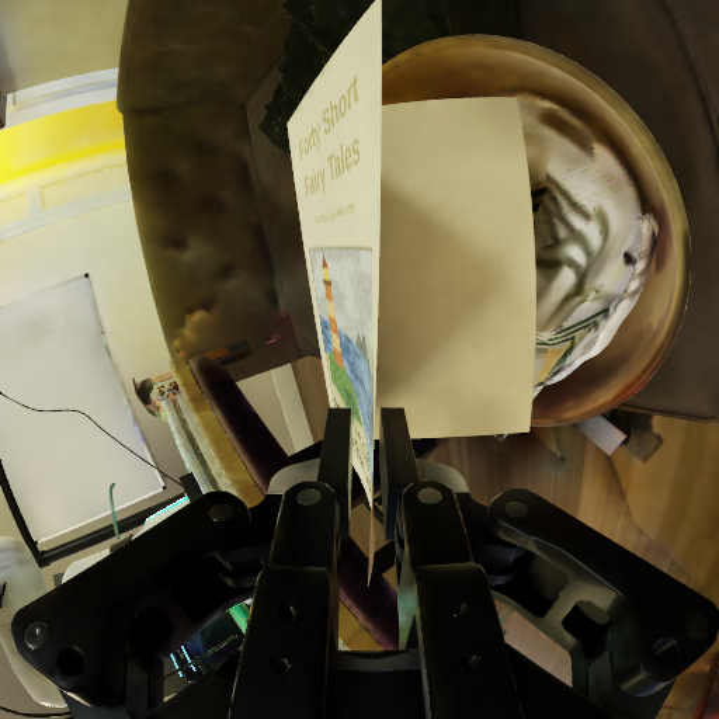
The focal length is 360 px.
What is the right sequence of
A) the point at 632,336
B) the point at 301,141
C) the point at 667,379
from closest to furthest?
the point at 301,141
the point at 632,336
the point at 667,379

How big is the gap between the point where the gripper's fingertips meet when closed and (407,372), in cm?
9.6

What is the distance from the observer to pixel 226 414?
1.620ft

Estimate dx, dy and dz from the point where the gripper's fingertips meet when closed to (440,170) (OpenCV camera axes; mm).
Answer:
(40, -122, 48)

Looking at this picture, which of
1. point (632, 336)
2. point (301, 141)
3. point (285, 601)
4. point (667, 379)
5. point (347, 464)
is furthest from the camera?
point (667, 379)

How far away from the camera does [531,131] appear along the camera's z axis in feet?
0.61

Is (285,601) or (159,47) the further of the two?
(159,47)

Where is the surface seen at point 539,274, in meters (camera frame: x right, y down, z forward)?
(0.115, -0.054, 0.208)

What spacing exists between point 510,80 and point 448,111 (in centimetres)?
8.8

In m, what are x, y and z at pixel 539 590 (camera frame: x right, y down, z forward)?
(0.043, 0.055, 0.066)

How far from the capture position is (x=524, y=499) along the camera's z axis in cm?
6.9

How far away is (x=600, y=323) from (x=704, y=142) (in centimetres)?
18.6

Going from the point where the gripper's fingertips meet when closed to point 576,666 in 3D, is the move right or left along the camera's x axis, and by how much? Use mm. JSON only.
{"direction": "right", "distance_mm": 44}

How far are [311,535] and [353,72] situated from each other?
123mm

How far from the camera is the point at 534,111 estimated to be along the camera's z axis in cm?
18.2

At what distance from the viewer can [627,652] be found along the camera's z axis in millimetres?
34

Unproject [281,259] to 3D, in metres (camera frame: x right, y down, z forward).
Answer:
(-0.170, -0.219, 0.756)

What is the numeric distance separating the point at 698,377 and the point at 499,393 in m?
0.21

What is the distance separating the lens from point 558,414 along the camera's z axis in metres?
0.24

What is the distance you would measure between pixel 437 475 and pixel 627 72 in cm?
34.6

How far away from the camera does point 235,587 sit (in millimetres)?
71

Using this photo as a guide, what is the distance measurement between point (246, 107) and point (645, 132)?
0.85 m

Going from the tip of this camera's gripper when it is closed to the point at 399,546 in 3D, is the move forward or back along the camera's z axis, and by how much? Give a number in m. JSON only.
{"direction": "back", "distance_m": 0.041}

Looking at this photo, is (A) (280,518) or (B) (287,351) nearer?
(A) (280,518)

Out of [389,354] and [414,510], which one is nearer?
[414,510]

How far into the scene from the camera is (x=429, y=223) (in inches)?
6.98

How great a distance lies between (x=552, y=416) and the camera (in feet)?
0.79
